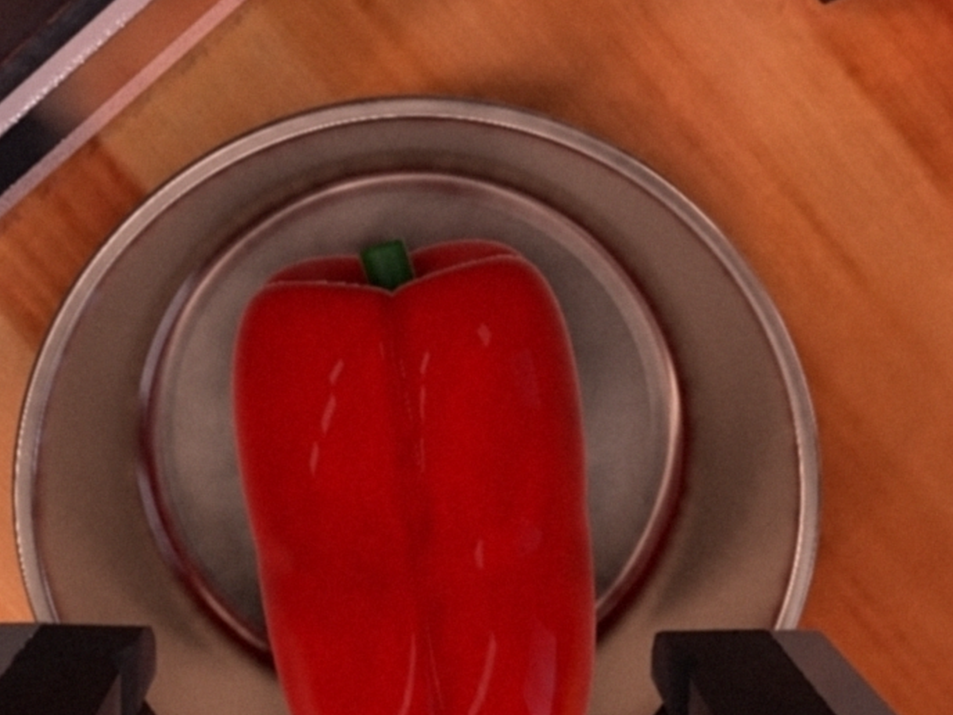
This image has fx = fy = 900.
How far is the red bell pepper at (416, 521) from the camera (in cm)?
10.7
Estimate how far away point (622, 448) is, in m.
0.143
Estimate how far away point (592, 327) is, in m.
0.142
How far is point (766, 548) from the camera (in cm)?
11.9
